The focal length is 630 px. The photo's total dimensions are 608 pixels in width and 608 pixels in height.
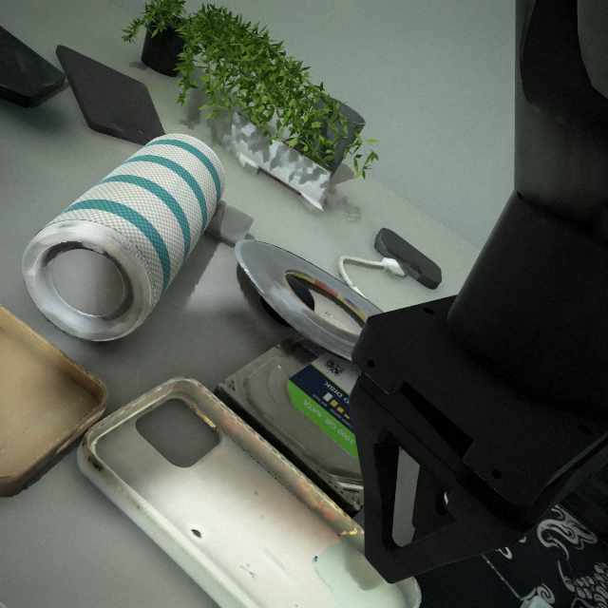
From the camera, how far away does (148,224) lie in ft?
1.12

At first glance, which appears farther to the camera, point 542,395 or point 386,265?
point 386,265

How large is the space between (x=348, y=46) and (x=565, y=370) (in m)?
0.73

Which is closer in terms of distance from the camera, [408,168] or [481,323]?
[481,323]

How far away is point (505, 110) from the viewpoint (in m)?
0.77

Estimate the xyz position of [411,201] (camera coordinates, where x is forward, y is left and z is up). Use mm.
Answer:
(851, -146, 138)

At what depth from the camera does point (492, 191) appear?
0.81m

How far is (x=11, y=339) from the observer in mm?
321

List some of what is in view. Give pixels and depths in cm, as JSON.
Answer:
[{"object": "grey white holder", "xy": [291, 171], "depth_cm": 65.9}, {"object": "striped cylindrical speaker", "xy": [85, 275], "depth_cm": 33.1}, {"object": "white cable", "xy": [387, 263], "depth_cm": 62.4}, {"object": "phone case", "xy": [245, 512], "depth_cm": 30.6}, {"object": "dark rectangular slab", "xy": [98, 85], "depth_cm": 61.7}, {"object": "dark grey rounded bar", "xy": [419, 261], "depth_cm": 66.0}]

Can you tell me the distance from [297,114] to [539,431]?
50.4cm

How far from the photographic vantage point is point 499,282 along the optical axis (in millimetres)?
176

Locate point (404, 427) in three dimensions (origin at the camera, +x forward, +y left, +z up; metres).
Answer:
(0.192, -0.031, -0.038)

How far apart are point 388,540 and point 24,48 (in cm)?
56.7

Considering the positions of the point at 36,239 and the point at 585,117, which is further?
the point at 36,239

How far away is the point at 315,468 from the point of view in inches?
13.15

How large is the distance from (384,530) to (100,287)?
0.640 feet

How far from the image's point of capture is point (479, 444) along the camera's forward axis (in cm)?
16.0

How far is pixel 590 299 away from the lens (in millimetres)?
161
